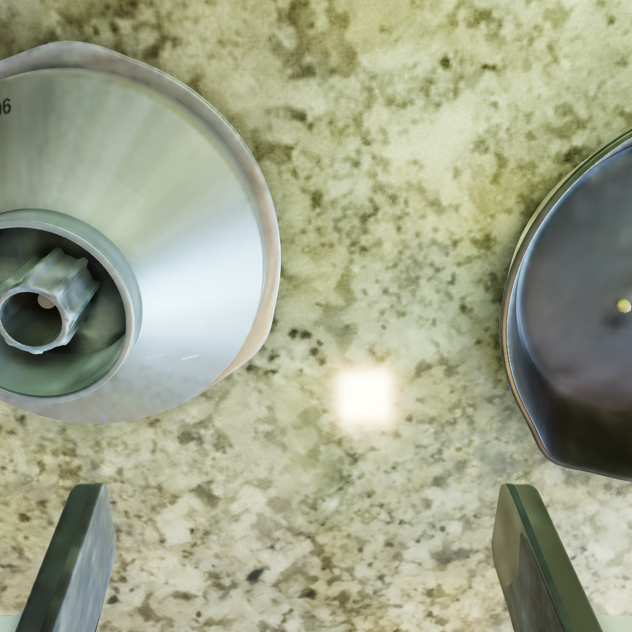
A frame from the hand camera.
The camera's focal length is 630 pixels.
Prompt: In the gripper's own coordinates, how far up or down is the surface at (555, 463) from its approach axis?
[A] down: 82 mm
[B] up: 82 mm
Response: A

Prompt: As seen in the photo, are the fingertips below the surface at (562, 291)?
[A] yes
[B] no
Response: A

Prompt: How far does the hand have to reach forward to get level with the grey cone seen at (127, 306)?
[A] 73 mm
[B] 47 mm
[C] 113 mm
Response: B

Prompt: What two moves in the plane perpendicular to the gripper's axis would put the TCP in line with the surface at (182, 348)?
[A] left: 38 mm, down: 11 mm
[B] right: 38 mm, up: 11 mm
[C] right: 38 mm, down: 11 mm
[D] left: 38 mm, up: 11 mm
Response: A

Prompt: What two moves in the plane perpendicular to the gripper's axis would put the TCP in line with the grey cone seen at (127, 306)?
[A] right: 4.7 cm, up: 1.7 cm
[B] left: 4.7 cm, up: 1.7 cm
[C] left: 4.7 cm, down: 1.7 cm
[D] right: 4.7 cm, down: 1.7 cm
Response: B

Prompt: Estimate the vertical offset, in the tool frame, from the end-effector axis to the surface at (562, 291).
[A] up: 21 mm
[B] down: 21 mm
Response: B

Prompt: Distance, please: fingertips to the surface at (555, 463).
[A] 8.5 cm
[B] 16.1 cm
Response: B

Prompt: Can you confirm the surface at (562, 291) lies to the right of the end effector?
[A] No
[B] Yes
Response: B

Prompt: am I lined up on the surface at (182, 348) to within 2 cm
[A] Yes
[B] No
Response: B

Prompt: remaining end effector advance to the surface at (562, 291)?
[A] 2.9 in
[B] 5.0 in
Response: B

